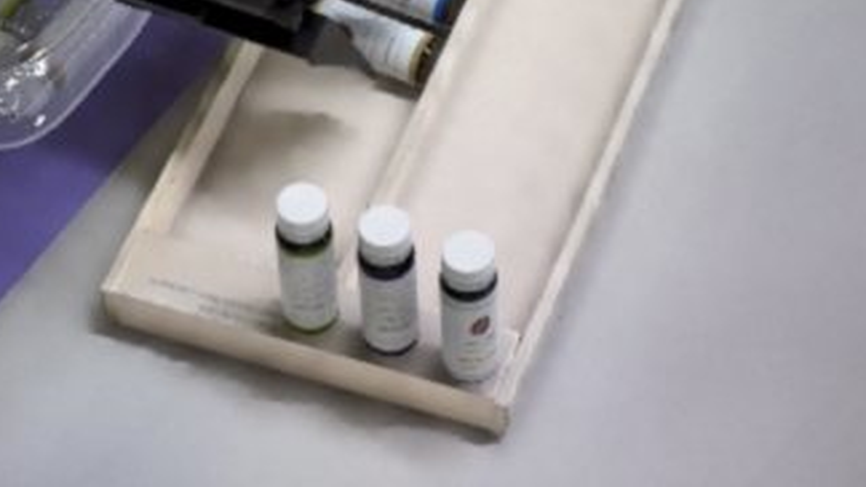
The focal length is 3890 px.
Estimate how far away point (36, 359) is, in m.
1.67
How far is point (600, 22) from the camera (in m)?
1.76
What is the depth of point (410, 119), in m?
1.70
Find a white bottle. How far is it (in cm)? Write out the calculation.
Position in the image: (319, 276)
Endpoints: (281, 279), (336, 275)
Size in the image = √((336 − 281)² + (279 − 275)²) = 55 px
Physical size ≈ 2.3 cm
Depth = focal length × physical size / size in the image = 3890 × 2.3 / 55 = 162.7 cm
